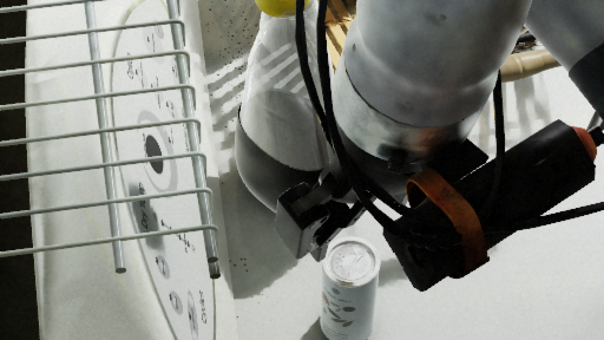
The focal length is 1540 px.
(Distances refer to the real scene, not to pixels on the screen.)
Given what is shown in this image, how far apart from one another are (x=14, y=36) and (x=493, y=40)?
1856mm

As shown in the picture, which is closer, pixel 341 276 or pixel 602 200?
pixel 341 276

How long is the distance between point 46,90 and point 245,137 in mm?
158

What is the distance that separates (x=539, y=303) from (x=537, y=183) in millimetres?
310

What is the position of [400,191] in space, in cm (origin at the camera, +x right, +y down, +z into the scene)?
(6.0, 1.3, 93.6)

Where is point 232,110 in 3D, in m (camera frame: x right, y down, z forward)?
(-0.058, -0.050, 1.292)

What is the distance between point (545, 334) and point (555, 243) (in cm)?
8.4

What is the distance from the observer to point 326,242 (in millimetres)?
1006

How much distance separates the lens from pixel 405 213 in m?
0.848

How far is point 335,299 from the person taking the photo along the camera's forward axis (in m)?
1.112

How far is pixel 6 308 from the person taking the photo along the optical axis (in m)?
2.236

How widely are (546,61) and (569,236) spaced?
15.1 centimetres

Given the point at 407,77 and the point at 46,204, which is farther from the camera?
the point at 46,204

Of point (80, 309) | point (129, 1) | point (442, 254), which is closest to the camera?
point (442, 254)

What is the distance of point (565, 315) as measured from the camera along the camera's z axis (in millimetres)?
1181

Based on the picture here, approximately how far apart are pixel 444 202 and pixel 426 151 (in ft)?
0.105

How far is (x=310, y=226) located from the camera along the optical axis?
950mm

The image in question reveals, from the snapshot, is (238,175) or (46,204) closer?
(46,204)

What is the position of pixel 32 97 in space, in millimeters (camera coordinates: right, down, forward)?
(-194, -52, 1111)

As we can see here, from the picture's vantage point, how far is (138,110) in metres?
1.154

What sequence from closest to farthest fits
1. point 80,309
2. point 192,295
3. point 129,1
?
point 80,309 → point 192,295 → point 129,1

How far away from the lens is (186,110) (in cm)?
90.9

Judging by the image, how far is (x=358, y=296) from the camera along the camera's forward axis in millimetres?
1105
